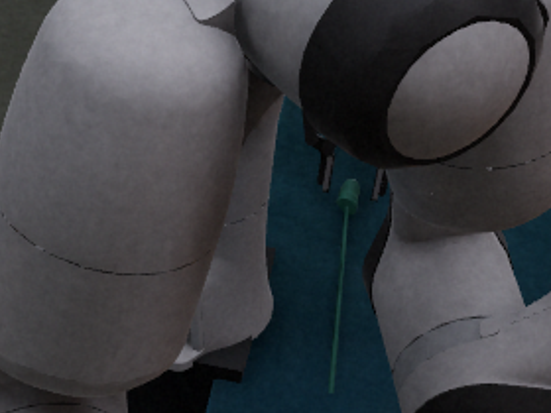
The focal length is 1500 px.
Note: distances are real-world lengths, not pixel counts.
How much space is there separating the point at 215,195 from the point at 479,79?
130mm

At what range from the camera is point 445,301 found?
0.960 metres

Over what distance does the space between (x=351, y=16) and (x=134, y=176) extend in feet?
0.373

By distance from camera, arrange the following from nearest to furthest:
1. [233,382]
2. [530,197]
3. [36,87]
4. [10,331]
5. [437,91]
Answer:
[437,91] → [36,87] → [10,331] → [530,197] → [233,382]

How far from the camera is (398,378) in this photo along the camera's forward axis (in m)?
0.966

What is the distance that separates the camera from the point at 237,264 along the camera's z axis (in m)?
1.307

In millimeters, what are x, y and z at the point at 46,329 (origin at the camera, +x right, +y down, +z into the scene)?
(-104, 56, 672)

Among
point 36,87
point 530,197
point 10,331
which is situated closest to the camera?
point 36,87

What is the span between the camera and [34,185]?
63.8 cm

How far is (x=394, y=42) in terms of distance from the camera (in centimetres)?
57.5

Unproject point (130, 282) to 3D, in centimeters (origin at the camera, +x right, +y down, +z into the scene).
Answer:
(-6.4, 3.3, 65.5)

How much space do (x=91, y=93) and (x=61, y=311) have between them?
110 mm

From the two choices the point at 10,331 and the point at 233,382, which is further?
the point at 233,382

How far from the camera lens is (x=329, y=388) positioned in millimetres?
1340

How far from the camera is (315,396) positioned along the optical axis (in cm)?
133.3

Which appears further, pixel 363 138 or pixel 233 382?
pixel 233 382

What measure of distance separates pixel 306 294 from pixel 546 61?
2.454 feet

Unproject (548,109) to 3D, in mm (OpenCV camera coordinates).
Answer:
(129, -46, 726)

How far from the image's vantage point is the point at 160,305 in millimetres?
674

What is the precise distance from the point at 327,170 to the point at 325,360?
23.4 centimetres

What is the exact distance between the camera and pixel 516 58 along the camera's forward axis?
1.976 ft

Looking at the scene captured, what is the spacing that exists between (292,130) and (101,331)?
97.1 centimetres

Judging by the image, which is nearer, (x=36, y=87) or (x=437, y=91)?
(x=437, y=91)
